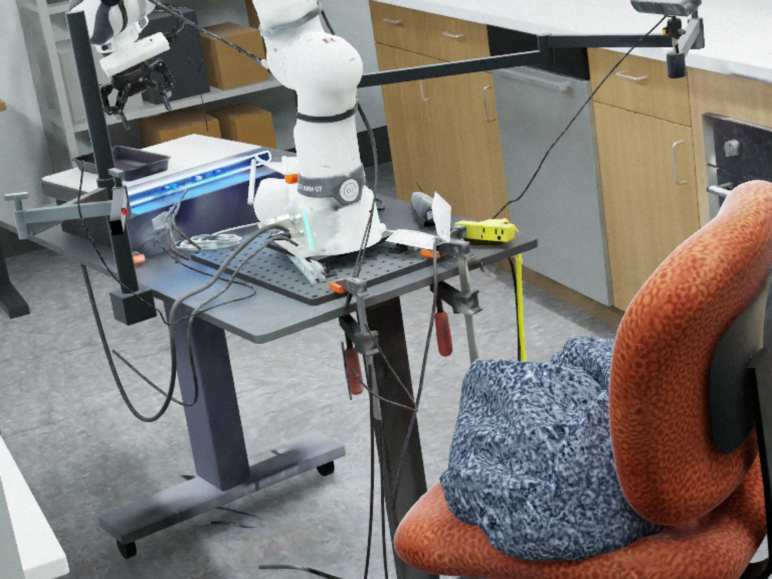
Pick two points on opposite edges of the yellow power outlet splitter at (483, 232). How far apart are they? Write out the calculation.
Physical span ≈ 8.8 cm
Edge pixels: (466, 234), (514, 231)
Span in pixels = sqrt((514 - 466)^2 + (234 - 231)^2) = 48 px
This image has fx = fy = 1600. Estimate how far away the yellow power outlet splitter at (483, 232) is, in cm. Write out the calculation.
Distance from the camera = focal length * physical span / span in pixels = 1600 * 8.8 / 48 = 293.3 cm
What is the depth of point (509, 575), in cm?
237.0
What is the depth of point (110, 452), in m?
4.192
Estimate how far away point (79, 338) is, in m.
5.101
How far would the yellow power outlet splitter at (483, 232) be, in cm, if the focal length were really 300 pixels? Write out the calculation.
Distance from the camera = focal length * physical span / span in pixels = 300 * 8.8 / 48 = 55.0 cm
